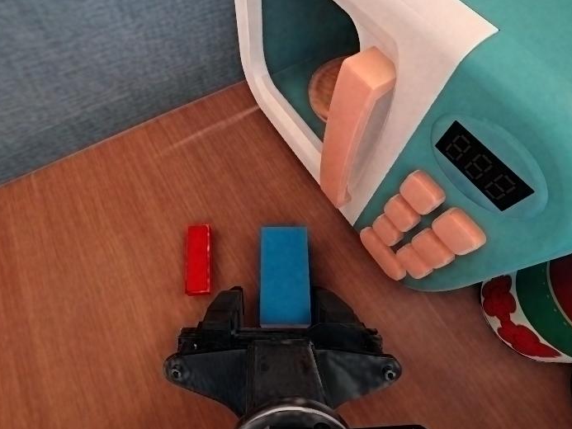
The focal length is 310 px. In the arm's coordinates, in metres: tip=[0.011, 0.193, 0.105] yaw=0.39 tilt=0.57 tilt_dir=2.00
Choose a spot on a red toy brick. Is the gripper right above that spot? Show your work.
Red toy brick: at (199, 262)
Going straight down, the gripper lands at: (277, 304)
Error right in the image ≈ -0.052 m
Error up in the image ≈ 0.026 m
Image right, in the arm's axes = (cos(yaw), sin(yaw)) = (cos(0.39), sin(0.39)) = (0.925, 0.380)
Image up, in the arm's axes = (-sin(yaw), cos(yaw)) = (-0.380, 0.925)
Move = error right × image right + error up × image up = -0.052 × (0.925, 0.380) + 0.026 × (-0.380, 0.925) = (-0.058, 0.004) m
New position = tip + move = (0.011, 0.193) + (-0.058, 0.004) = (-0.047, 0.197) m
Distance to move = √((-0.058)² + 0.004²) = 0.058 m
Lined up (within 0.02 m)? 0.058 ≥ 0.02, so no
